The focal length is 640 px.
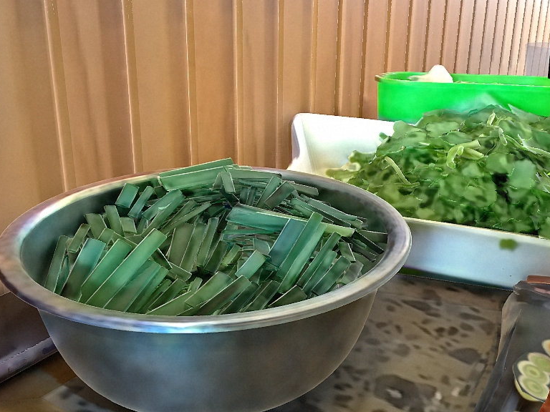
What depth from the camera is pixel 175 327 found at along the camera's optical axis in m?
0.248

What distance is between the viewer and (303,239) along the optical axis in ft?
1.032

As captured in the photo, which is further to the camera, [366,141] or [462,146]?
[366,141]

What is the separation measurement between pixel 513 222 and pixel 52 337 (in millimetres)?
281

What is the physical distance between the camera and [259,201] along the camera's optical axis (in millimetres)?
373

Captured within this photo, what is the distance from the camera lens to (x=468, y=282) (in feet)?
1.460

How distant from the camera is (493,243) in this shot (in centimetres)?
40.6

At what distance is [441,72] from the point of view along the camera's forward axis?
67.0 centimetres

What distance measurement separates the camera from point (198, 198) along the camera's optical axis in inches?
15.77

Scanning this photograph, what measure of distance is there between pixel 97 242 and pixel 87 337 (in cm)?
5.3

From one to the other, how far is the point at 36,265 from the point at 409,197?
0.242 metres

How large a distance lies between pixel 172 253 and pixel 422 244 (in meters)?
0.172

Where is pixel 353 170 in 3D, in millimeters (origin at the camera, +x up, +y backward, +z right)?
(33, -601, 74)

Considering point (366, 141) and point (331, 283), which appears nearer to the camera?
point (331, 283)

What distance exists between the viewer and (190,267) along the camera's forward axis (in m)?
0.349

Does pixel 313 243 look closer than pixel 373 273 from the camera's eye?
No

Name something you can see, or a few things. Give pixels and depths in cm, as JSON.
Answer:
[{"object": "leek strip", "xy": [187, 180], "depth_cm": 40.1}]

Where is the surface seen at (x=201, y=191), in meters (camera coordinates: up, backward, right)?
(0.009, -0.407, -0.046)
